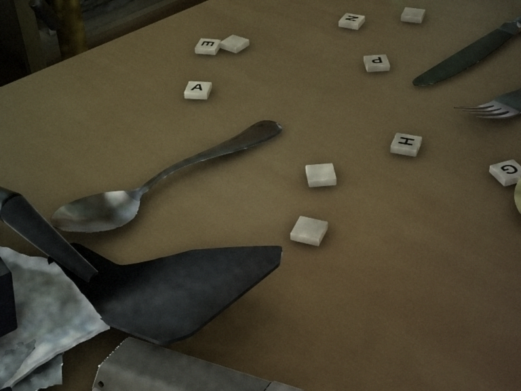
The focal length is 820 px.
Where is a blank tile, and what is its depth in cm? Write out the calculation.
Position in the image: (304, 229)
Opposite edges: (293, 227), (324, 234)
Size in pixels = sqrt((324 - 293)^2 + (234 - 227)^2) = 32 px
Actual size: about 2.0 cm
Distance from the camera = focal length * actual size / size in pixels = 820 * 2.0 / 32 = 51.2 cm
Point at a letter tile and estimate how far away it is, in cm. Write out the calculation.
Position in the image: (201, 94)
Opposite edges: (185, 89), (210, 90)
Size in pixels = sqrt((210 - 185)^2 + (90 - 89)^2) = 25 px
Actual size: about 2.0 cm
Distance from the camera = focal length * actual size / size in pixels = 820 * 2.0 / 25 = 65.6 cm
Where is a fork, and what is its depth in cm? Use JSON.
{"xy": [508, 100], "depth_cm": 62.6}
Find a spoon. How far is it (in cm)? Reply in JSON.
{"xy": [110, 206], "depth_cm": 54.2}
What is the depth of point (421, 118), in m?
0.617
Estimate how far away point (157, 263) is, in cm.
49.3
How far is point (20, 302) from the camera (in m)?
0.457
